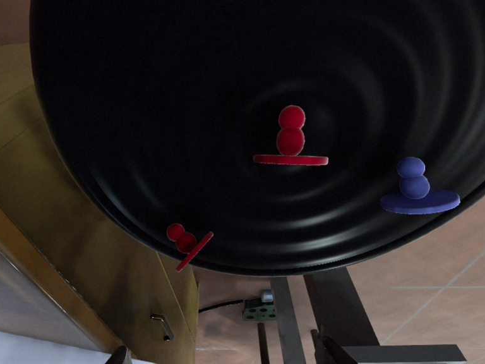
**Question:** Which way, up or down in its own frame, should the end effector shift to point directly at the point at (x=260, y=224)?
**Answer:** down

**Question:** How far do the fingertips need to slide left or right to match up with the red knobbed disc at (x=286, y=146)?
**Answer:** right: 36 mm

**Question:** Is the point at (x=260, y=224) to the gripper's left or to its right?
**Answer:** right

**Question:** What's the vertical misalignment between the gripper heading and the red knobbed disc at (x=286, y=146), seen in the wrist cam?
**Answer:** up: 60 mm

